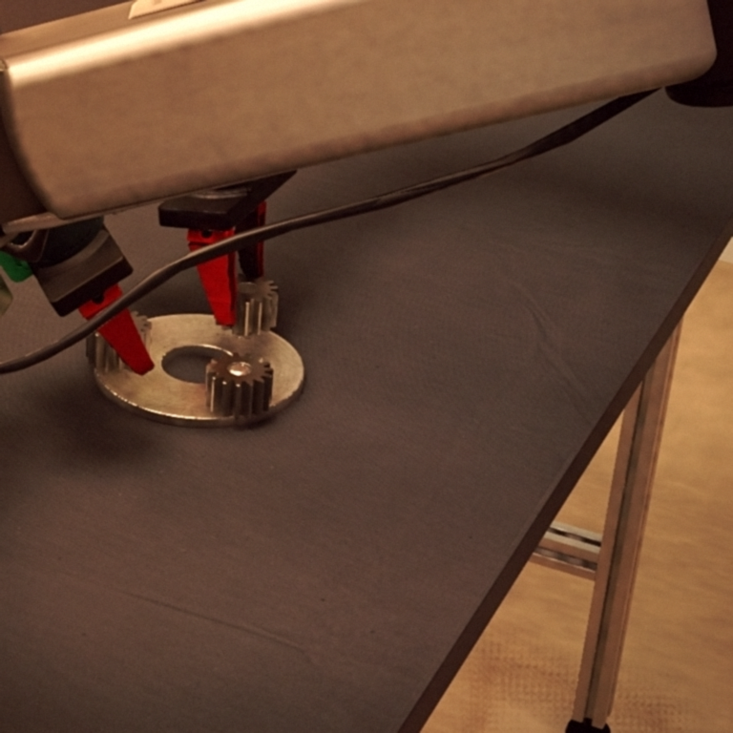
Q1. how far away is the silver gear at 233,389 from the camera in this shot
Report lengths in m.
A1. 1.29 m

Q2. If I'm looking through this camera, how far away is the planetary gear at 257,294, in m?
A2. 1.37 m

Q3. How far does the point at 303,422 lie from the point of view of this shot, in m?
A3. 1.32 m

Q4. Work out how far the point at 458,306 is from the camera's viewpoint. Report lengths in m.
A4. 1.47 m

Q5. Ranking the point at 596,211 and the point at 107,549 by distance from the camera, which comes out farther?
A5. the point at 596,211

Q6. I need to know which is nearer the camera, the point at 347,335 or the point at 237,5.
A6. the point at 237,5

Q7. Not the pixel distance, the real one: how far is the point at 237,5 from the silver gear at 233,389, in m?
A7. 0.51 m

